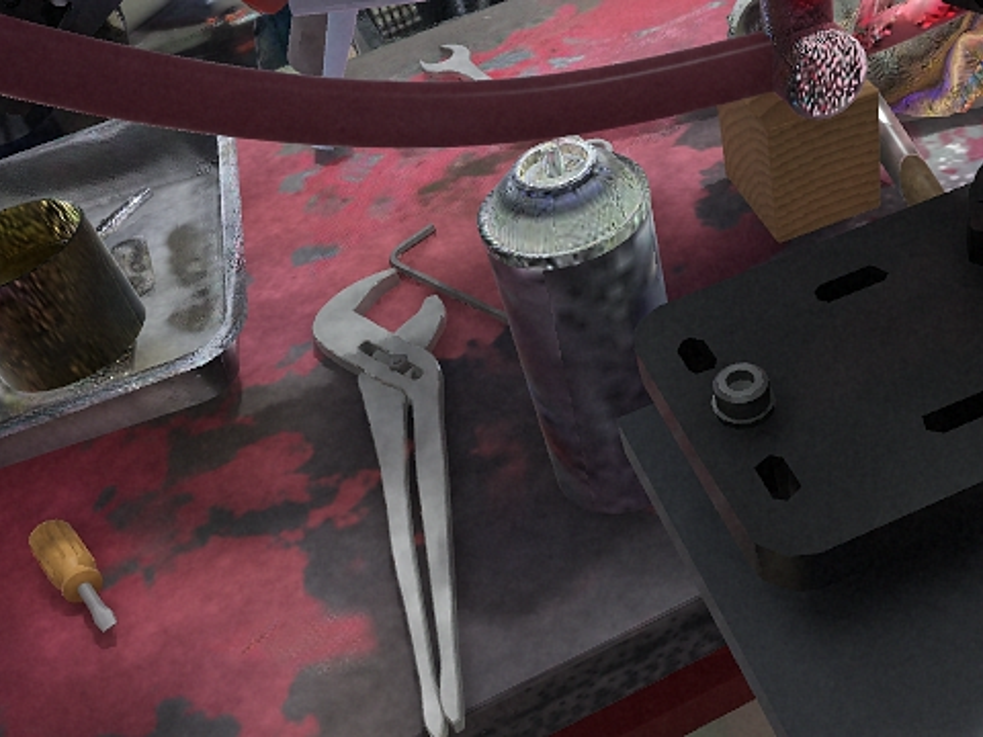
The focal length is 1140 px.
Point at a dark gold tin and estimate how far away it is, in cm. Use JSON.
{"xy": [50, 340], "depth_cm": 56.9}
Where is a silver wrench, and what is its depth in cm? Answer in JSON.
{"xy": [457, 64], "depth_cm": 80.6}
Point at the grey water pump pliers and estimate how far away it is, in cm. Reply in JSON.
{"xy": [404, 361], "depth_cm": 58.1}
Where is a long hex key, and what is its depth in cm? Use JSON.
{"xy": [472, 299], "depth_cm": 61.9}
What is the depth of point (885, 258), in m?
0.232
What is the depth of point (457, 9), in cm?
164.8
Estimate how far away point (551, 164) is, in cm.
40.6
